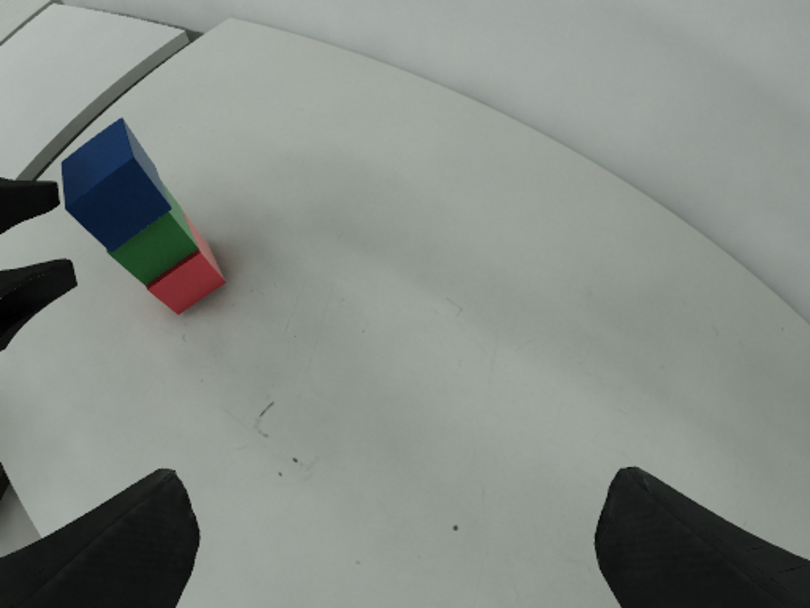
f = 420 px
[INFO] required lateral move for point (616,390): right
[INFO] fingertip-to-red cube at (200,277) displacement: 15.4 centimetres left; 0.9 centimetres up; 22.8 centimetres forward
[INFO] the blue cube at (111,176) camera range: 18.2 centimetres
[INFO] the green cube at (163,238) position wrt fingertips: 15.9 centimetres left; 4.4 centimetres up; 18.7 centimetres forward
[INFO] remaining stroke from the jaw tips to point (744,149): 20.1 centimetres
[INFO] the blue cube at (111,176) left or right of hand: left
[INFO] distance from fingertips to point (510,46): 38.1 centimetres
[INFO] gripper centering move for point (744,149): 27.2 centimetres right; 12.2 centimetres up
